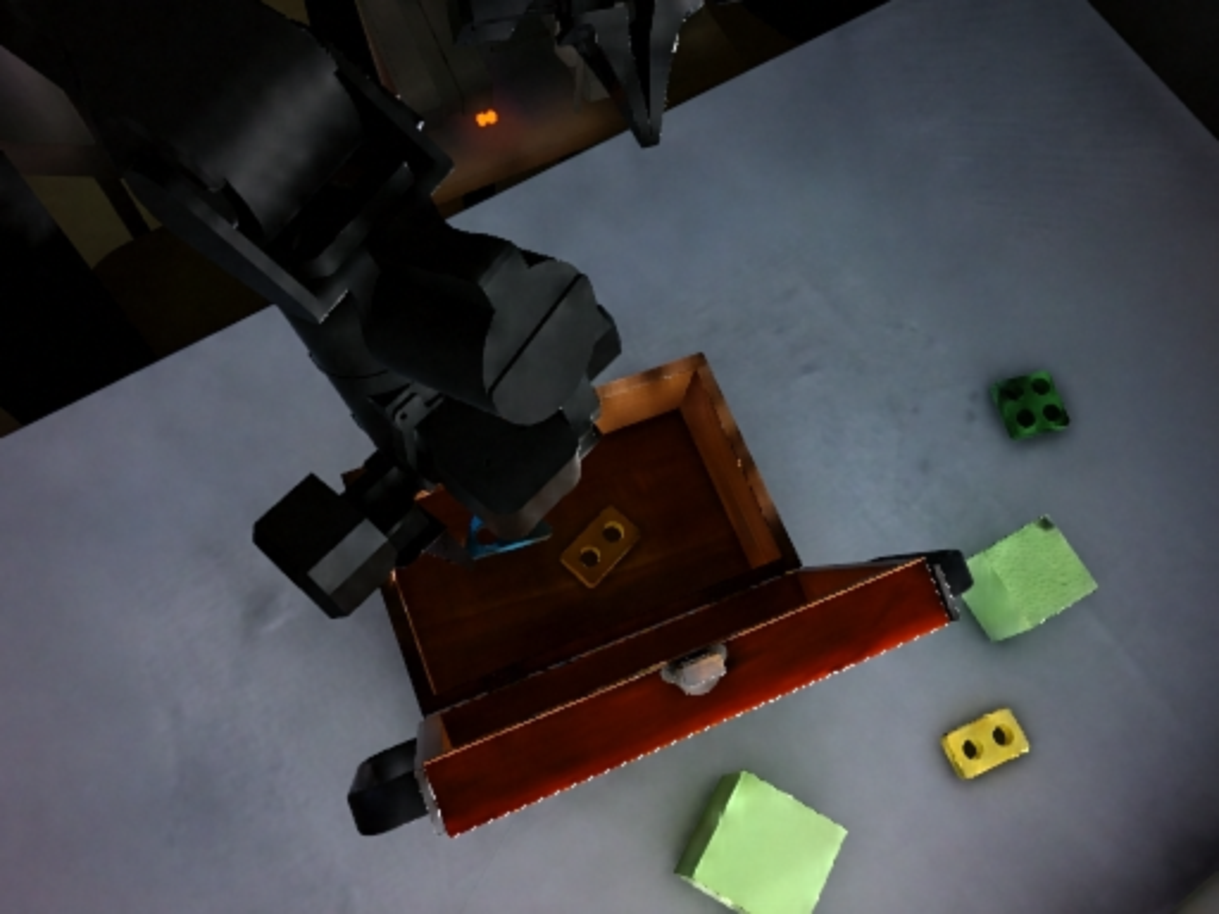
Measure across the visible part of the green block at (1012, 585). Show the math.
True size ≈ 6.9 cm
Edges: (971, 610), (1072, 550)
Apparent size = √((1072 - 971)² + (610 - 550)²) = 117 px
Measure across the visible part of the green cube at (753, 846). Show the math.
True size ≈ 7.5 cm
Edges: (700, 820), (824, 882)
Apparent size = √((824 - 700)² + (882 - 820)²) = 139 px
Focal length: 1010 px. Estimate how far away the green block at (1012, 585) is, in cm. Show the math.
Distance from the camera = focal length × true size / apparent size = 1010 × 6.9 / 117 = 59.6 cm
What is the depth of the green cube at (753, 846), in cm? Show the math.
Distance from the camera = focal length × true size / apparent size = 1010 × 7.5 / 139 = 54.5 cm
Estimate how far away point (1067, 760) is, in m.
0.598
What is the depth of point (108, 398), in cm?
62.1
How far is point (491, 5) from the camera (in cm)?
50.9
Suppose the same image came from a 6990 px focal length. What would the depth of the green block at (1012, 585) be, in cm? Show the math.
Distance from the camera = focal length × true size / apparent size = 6990 × 6.9 / 117 = 412.2 cm
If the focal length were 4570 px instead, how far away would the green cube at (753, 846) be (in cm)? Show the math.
Distance from the camera = focal length × true size / apparent size = 4570 × 7.5 / 139 = 246.6 cm
